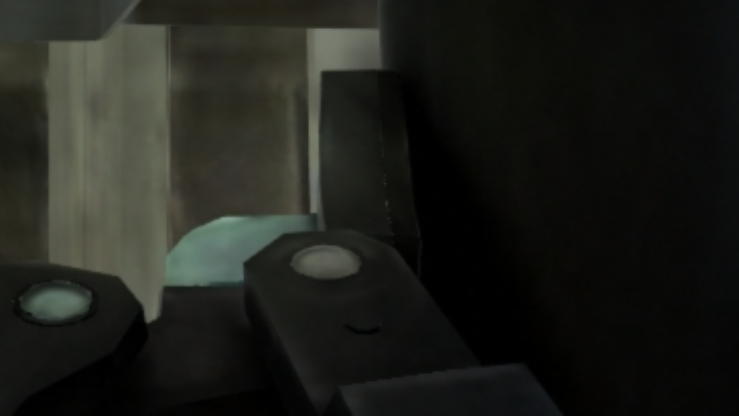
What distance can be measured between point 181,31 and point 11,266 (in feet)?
0.635

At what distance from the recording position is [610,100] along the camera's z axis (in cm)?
14.7

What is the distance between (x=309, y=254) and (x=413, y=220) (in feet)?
0.046

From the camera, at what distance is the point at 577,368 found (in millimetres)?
141

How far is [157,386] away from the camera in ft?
0.386

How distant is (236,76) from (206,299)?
0.613 ft

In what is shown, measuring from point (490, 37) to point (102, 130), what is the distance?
6.56 inches

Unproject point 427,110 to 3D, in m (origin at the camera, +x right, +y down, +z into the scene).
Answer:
(0.005, -0.009, 0.156)

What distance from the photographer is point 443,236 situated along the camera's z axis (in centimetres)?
15.1

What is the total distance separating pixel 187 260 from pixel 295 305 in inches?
0.73

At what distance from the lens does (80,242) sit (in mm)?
309

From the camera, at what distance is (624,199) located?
0.145 metres

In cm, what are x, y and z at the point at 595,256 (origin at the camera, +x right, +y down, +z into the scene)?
(1.8, 0.4, 14.3)

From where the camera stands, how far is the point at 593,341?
14.1cm

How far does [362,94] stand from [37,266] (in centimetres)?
4.4

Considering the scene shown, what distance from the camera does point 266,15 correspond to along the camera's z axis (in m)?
0.314

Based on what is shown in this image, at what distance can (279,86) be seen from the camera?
31.5 cm

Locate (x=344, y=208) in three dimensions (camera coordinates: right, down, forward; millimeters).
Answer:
(-2, 0, 136)
